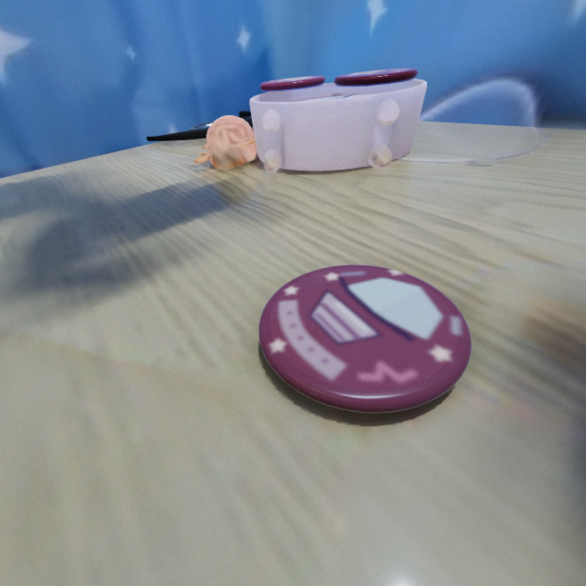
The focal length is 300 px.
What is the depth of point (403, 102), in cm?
17.7
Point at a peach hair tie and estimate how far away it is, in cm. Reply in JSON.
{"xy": [230, 130], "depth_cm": 21.4}
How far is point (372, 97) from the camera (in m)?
0.169
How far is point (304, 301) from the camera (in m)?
0.084
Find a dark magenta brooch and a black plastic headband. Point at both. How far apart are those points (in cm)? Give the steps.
Dark magenta brooch: pixel (363, 79), depth ~ 18.0 cm
Black plastic headband: pixel (167, 137), depth ~ 33.0 cm
Gap across the image ~ 17.4 cm
Depth gap = 33.0 - 18.0 = 15.0 cm
Straight-line distance = sqrt(gap across the image**2 + depth gap**2) = sqrt(17.4**2 + 15.0**2) = 23.0 cm
